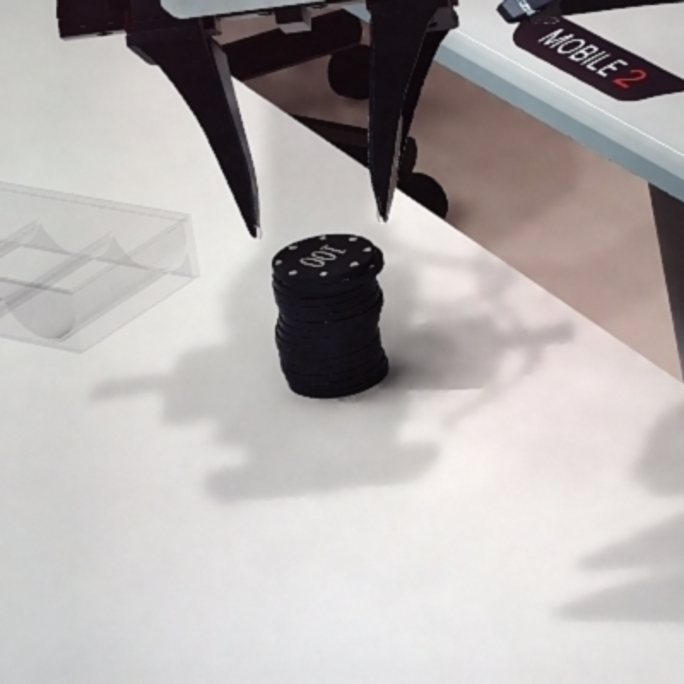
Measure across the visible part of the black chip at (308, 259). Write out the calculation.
True size ≈ 3.9 cm
Edges: (272, 259), (374, 259)
Size in pixels = 374 - 272 = 102 px
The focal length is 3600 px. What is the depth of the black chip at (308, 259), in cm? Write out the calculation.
Depth = focal length · true size / size in pixels = 3600 · 3.9 / 102 = 137.6 cm
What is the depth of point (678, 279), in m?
1.875
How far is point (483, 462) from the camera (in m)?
1.276
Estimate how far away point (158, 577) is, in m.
1.230
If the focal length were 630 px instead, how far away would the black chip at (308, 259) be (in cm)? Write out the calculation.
Depth = focal length · true size / size in pixels = 630 · 3.9 / 102 = 24.1 cm
